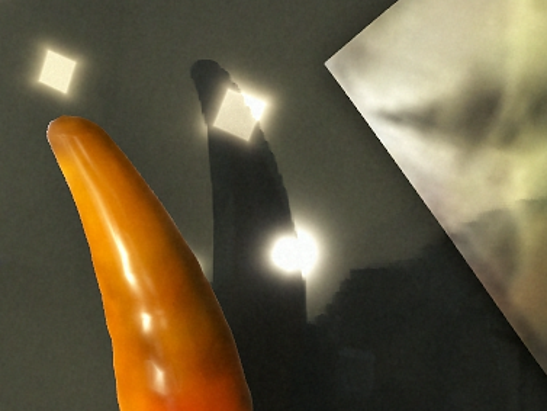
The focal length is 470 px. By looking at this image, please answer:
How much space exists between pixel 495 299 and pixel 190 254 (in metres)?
0.081

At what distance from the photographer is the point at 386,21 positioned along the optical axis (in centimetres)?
11.7

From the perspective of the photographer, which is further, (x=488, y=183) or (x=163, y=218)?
(x=488, y=183)

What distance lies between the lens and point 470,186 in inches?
4.75

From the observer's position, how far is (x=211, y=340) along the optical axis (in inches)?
3.27

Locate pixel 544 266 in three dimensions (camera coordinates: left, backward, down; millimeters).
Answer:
(-63, -121, 14)

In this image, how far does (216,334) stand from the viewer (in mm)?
84

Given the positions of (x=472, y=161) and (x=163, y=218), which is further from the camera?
(x=472, y=161)

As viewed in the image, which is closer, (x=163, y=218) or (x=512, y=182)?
(x=163, y=218)

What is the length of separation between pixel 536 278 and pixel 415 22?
2.65 inches

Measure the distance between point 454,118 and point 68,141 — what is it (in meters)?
0.089

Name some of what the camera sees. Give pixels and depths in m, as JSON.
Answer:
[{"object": "orange carrot", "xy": [202, 403], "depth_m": 0.082}]

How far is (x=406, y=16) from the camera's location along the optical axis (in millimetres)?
116

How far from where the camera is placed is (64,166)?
74 mm

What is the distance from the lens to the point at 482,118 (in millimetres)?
118

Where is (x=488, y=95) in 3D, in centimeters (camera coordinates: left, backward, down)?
(-4.9, -11.7, -2.6)

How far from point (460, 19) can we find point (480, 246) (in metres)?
0.054

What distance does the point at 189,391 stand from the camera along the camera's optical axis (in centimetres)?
8.0
